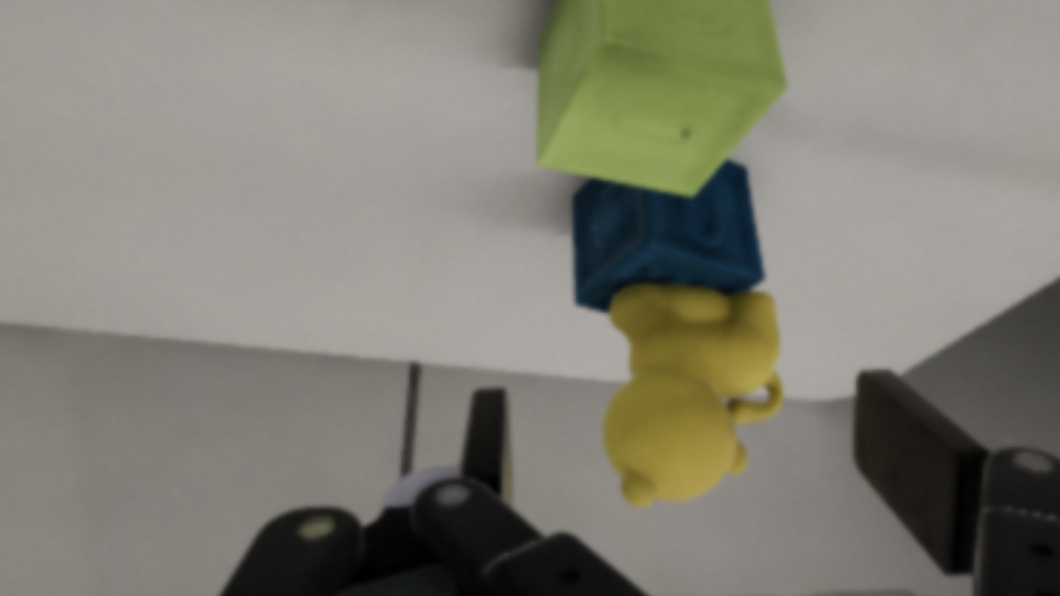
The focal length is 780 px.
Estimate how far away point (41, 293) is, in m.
0.418
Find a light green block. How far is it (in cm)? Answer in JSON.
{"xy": [654, 116], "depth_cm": 21.9}
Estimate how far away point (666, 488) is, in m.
0.256
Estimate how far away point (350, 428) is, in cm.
46.9
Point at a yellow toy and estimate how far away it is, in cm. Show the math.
Position in the image: (703, 328)
Edges: (691, 287), (691, 498)
Size in the image = 498 - 287 = 211 px
Actual size ≈ 7.7 cm
Depth = focal length × actual size / size in the image = 780 × 7.7 / 211 = 28.5 cm
